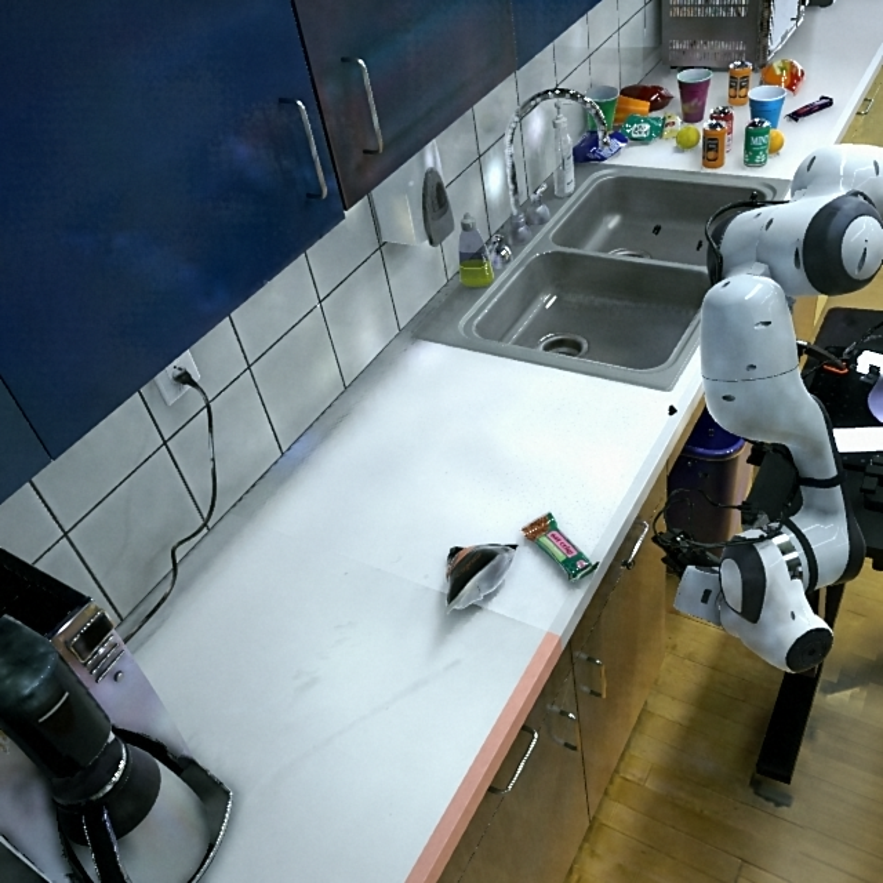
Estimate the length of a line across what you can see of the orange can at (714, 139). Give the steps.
True size ≈ 11.4 cm
Endpoints: (713, 169), (715, 120)
Apparent size = sqrt((715 - 713)^2 + (169 - 120)^2) = 49 px
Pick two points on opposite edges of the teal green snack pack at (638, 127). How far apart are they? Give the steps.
True size ≈ 10.7 cm
Endpoints: (622, 126), (661, 130)
Apparent size = sqrt((661 - 622)^2 + (130 - 126)^2) = 39 px
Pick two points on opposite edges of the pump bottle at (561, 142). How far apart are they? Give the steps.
True size ≈ 22.3 cm
Endpoints: (561, 102), (563, 197)
Apparent size = sqrt((563 - 561)^2 + (197 - 102)^2) = 95 px
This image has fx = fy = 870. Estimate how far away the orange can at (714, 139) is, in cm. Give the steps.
Depth = focal length * true size / apparent size = 870 * 11.4 / 49 = 202.4 cm
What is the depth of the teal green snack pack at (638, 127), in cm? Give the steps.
Depth = focal length * true size / apparent size = 870 * 10.7 / 39 = 238.7 cm
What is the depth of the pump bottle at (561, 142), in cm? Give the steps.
Depth = focal length * true size / apparent size = 870 * 22.3 / 95 = 204.2 cm
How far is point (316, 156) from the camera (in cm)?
88.5
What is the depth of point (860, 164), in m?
1.008
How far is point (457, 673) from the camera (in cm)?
118.0
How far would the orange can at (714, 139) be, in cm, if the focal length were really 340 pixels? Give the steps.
Depth = focal length * true size / apparent size = 340 * 11.4 / 49 = 79.1 cm
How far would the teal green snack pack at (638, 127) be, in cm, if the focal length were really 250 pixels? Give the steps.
Depth = focal length * true size / apparent size = 250 * 10.7 / 39 = 68.6 cm
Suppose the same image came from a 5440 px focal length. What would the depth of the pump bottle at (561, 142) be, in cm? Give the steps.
Depth = focal length * true size / apparent size = 5440 * 22.3 / 95 = 1277.0 cm
